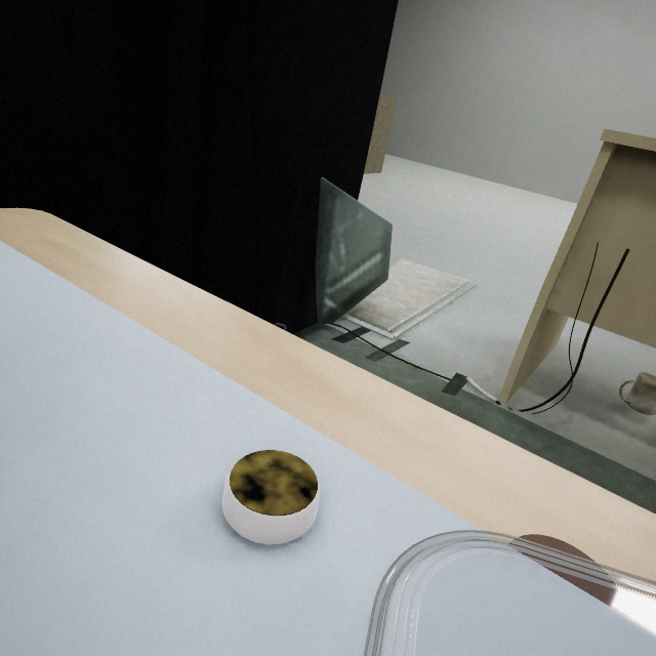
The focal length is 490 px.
<question>What's the range from the camera to the short cylinder at (260,493)?</question>
<answer>Approx. 0.18 m.</answer>
<question>How far from the short cylinder at (260,493) is the spot at (403,333)?</question>
<answer>Approx. 1.59 m.</answer>
<question>The spot at (100,285) and the spot at (342,193): distance?</question>
<answer>Approx. 1.11 m.</answer>
<question>At what distance from the camera does the spot at (265,256) appear?</question>
<answer>Approx. 1.54 m.</answer>
<question>Kindly provide the distance between the spot at (354,177) and the spot at (265,256).</question>
<answer>Approx. 0.36 m.</answer>
<question>Given the spot at (45,387) and the spot at (157,90), return the one farther from the camera.</question>
<answer>The spot at (157,90).</answer>
<question>Is the spot at (403,333) more in the foreground than the spot at (100,285)? Write 1 for yes and 0 for no.</question>
<answer>0</answer>
<question>What's the spatial distance between the spot at (157,90) and the spot at (45,387)?</question>
<answer>Approx. 1.41 m.</answer>
